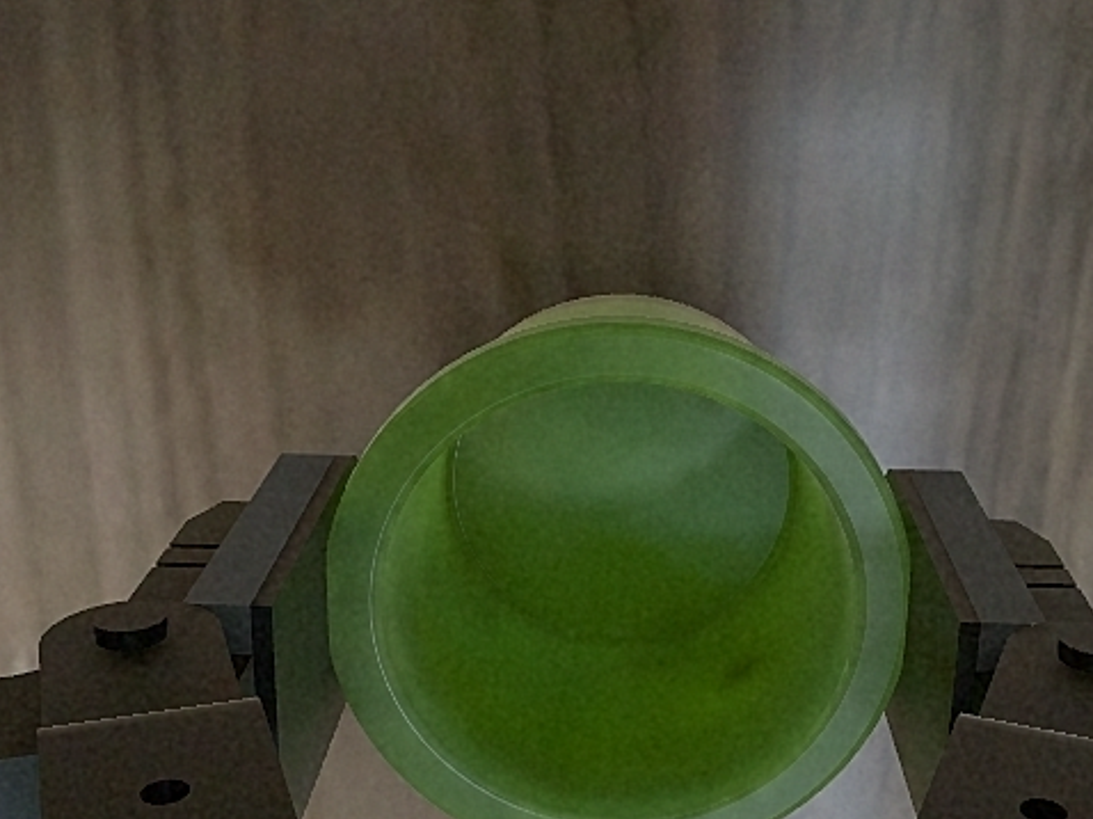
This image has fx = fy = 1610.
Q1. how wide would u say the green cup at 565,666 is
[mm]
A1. 51 mm.

